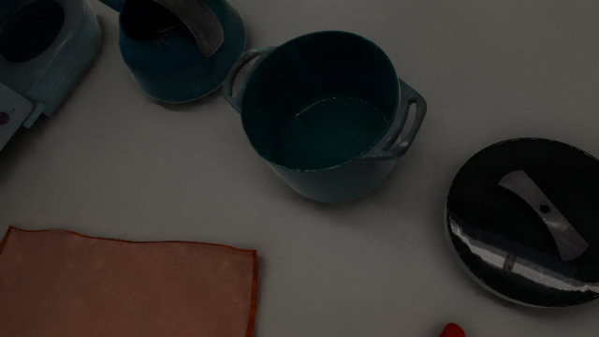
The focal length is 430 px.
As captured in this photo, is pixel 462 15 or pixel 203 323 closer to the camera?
pixel 203 323

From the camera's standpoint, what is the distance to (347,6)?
0.421 m

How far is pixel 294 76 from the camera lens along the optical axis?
1.149 ft

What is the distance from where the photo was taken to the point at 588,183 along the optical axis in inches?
10.89

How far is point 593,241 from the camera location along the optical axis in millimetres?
263

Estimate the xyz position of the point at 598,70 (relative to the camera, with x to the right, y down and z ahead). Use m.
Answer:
(0.234, -0.077, 0.334)

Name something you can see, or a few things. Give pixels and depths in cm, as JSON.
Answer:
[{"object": "black pan lid", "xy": [537, 206], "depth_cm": 26.6}, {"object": "teal pot", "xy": [314, 110], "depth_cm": 38.3}, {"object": "teal pan", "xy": [454, 248], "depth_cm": 28.5}]

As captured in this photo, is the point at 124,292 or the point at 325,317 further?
the point at 124,292

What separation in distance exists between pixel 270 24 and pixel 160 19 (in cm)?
12.5

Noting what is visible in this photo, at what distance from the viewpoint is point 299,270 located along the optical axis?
1.100 ft

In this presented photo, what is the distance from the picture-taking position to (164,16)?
1.517 ft

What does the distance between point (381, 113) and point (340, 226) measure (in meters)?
0.103

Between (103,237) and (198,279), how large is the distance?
0.110m

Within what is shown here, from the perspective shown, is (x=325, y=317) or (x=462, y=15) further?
(x=462, y=15)

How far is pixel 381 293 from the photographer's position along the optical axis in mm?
313

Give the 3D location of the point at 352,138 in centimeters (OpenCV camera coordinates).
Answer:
(4.5, -2.6, 36.3)

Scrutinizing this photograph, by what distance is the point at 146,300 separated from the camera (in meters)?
0.357

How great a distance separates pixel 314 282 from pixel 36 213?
0.292m
